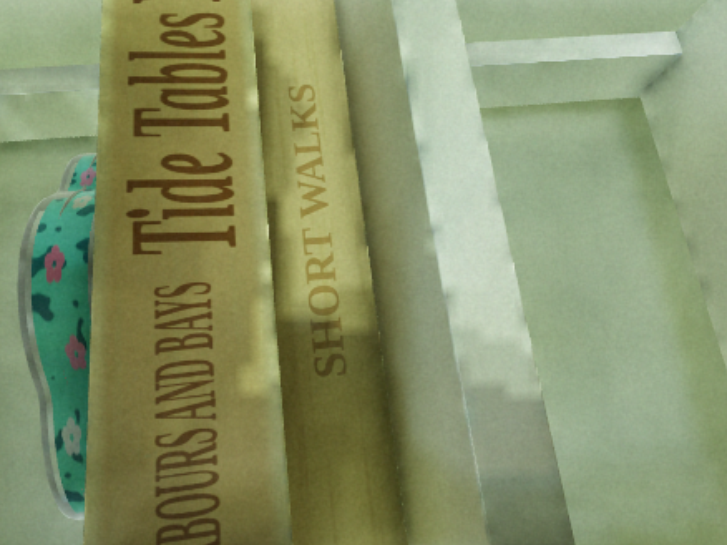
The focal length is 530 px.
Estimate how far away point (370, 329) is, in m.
0.167
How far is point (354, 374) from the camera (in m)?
0.163
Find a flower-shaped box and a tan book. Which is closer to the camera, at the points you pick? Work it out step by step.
Flower-shaped box: at (35, 376), depth ≈ 12.8 cm
Tan book: at (214, 529), depth ≈ 10.3 cm
Compare the depths: 10.3 < 12.8
Answer: tan book
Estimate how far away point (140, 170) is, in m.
0.128
